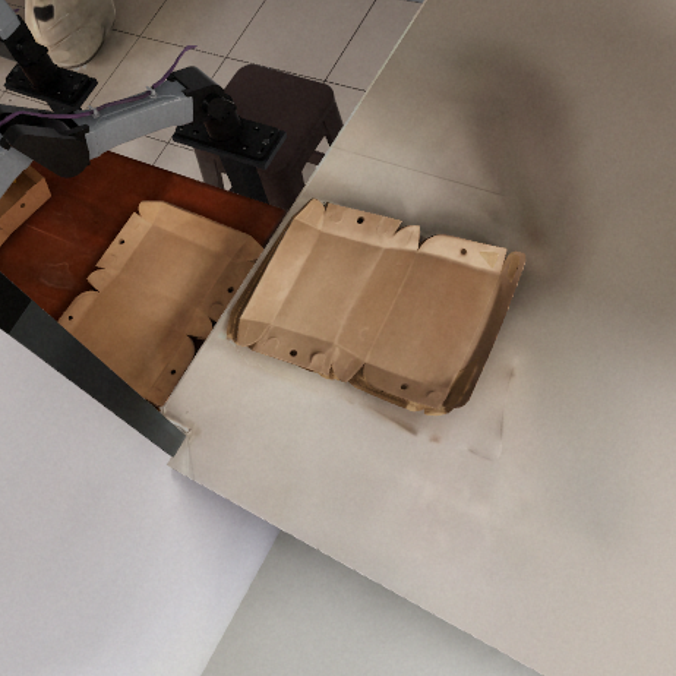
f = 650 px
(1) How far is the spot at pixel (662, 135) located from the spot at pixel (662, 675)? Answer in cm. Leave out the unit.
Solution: 75.5
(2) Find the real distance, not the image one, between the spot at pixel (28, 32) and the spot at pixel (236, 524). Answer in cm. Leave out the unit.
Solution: 104.6
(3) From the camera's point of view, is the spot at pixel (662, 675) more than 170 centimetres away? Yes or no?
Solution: no
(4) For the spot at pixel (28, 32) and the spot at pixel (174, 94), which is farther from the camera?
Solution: spot at pixel (28, 32)
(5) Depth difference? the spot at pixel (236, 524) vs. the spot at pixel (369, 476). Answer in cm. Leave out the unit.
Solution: 40.9
